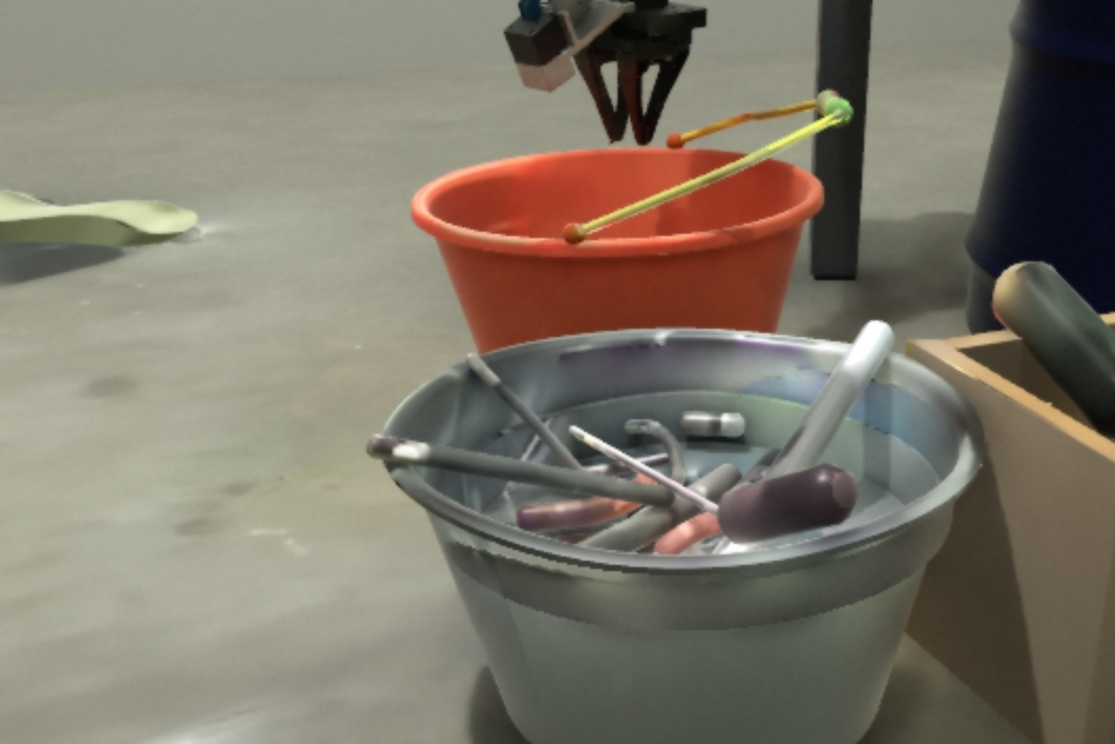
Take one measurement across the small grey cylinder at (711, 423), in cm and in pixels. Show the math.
True size ≈ 3.9 cm
Edges: (678, 423), (744, 423)
Size in the image = 744 − 678 = 66 px
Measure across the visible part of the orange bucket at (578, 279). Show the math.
True size ≈ 27.1 cm
Edges: (453, 286), (822, 207)
Size in the image = √((822 − 453)² + (286 − 207)²) = 377 px
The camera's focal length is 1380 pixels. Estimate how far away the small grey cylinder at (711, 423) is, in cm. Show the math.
Depth = focal length × true size ÷ size in the image = 1380 × 3.9 ÷ 66 = 81.5 cm
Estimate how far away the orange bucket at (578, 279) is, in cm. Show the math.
Depth = focal length × true size ÷ size in the image = 1380 × 27.1 ÷ 377 = 99.2 cm
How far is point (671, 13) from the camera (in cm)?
98.2
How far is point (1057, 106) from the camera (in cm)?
114.8
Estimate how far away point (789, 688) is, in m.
0.656
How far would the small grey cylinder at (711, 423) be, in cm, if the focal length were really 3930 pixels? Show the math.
Depth = focal length × true size ÷ size in the image = 3930 × 3.9 ÷ 66 = 232.2 cm
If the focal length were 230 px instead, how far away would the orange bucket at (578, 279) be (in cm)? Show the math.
Depth = focal length × true size ÷ size in the image = 230 × 27.1 ÷ 377 = 16.5 cm
